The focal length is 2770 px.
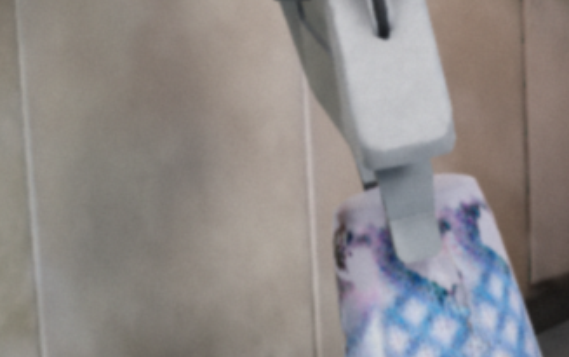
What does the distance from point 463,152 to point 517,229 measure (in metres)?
0.072

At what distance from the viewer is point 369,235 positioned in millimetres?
1076

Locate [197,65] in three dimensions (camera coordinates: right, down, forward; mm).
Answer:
(-41, -53, 1296)

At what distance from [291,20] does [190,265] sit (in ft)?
0.585

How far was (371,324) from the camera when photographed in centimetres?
108.1

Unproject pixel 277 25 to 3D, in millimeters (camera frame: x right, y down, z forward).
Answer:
(-3, -74, 1341)

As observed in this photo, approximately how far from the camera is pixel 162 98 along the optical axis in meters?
1.278

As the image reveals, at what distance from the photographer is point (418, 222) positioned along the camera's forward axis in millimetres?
1056

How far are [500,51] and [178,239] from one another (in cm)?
27.8

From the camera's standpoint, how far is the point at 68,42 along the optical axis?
1.224 meters

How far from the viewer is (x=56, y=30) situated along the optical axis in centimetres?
121.7

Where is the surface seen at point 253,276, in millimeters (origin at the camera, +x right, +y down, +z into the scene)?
(-15, 47, 1342)

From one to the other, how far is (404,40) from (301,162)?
377 millimetres

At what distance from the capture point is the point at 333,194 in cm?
138.7

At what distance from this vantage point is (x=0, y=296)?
1.203 meters

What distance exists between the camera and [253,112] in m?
1.331
